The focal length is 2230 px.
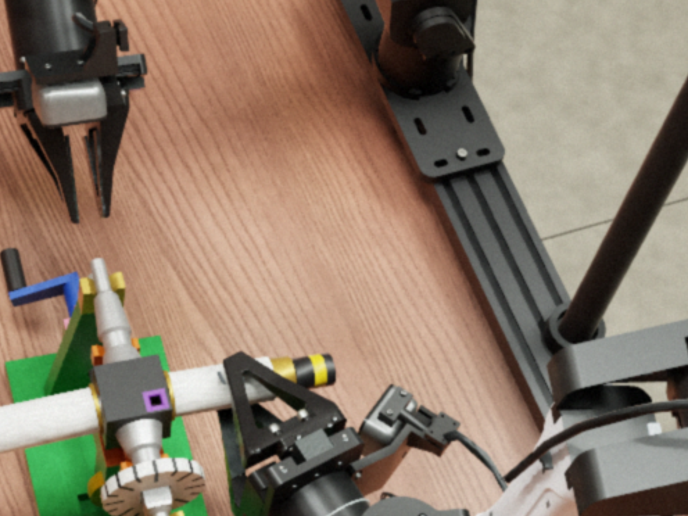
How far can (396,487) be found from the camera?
158.0cm

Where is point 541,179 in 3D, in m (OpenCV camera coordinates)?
(0.233, -0.092, 2.629)

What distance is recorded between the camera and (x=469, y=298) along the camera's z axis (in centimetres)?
166.8

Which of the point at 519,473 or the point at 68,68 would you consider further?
the point at 68,68

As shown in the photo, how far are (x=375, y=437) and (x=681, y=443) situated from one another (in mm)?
302

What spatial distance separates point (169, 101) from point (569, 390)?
63.0 centimetres

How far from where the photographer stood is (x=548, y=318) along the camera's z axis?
1630 millimetres

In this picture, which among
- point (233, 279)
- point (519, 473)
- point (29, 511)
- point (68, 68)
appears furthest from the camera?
point (233, 279)

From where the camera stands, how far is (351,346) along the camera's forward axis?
1.63 m

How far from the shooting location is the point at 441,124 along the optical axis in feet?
5.54

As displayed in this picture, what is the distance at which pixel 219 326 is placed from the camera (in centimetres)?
162.6

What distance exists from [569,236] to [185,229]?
39.54 inches

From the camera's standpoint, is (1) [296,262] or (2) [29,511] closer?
(2) [29,511]

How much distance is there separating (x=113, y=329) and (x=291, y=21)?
0.44 metres

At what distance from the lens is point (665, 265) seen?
102.04 inches

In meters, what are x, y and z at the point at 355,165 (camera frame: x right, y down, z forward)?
(0.009, -0.071, 1.715)

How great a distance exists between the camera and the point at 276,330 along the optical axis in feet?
5.35
